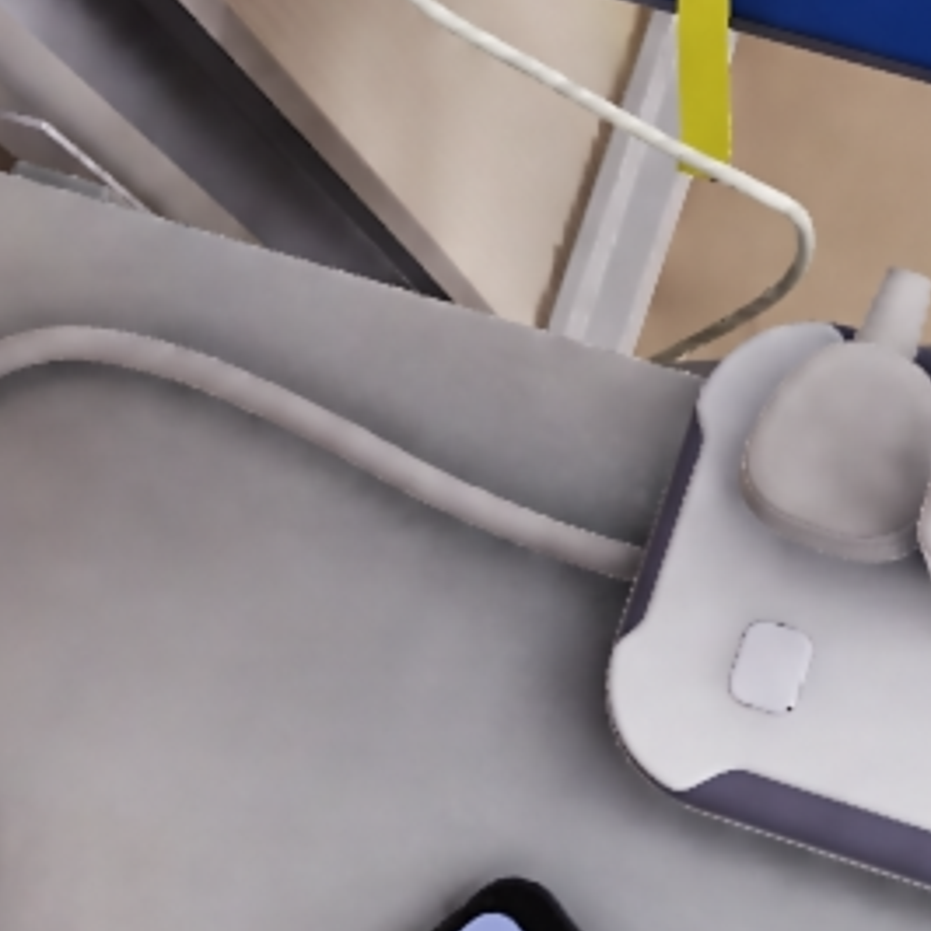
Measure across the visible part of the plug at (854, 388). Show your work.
Actual size ≈ 4.7 cm
Edge pixels: (819, 551), (875, 294)
Size in pixels = √((875 − 819)² + (551 − 294)²) = 263 px
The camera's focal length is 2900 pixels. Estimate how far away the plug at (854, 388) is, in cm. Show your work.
Depth = focal length × actual size ÷ size in pixels = 2900 × 4.7 ÷ 263 = 51.8 cm
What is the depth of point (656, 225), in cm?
118.2
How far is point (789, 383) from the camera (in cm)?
51.8
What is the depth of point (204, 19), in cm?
66.2
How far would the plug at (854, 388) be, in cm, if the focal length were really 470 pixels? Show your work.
Depth = focal length × actual size ÷ size in pixels = 470 × 4.7 ÷ 263 = 8.4 cm
